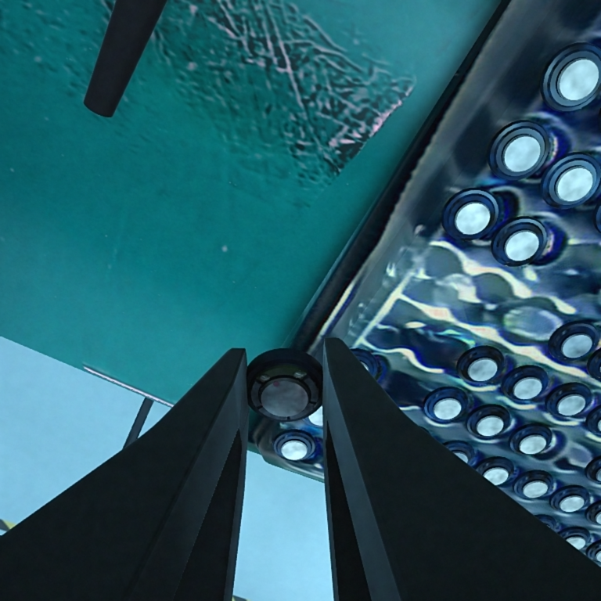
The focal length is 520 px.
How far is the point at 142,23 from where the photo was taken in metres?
0.09

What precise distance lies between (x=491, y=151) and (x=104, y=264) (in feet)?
0.40

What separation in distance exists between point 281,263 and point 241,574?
160.9cm

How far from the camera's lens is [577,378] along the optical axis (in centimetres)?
18.1

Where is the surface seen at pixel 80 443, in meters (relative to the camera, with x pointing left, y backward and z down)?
(0.526, -1.249, 0.342)

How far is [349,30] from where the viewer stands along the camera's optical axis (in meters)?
0.14

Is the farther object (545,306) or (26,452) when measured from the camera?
(26,452)

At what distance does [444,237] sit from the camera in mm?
152

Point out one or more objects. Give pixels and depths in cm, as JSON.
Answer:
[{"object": "clear plastic tray", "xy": [434, 277], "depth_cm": 15.9}, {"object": "dark blue round component", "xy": [561, 347], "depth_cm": 17.0}, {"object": "small round speaker", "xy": [282, 398], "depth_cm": 9.5}]

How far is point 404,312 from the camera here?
0.17 metres

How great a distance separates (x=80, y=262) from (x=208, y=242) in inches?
1.69

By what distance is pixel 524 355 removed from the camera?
175 mm

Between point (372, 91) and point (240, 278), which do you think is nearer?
point (372, 91)

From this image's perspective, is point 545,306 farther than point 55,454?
No

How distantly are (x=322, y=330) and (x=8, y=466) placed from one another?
138.9 cm

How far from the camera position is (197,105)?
0.474 ft

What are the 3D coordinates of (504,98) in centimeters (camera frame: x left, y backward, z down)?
(-5.2, -13.4, -5.2)

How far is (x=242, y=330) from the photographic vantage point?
18.5 cm
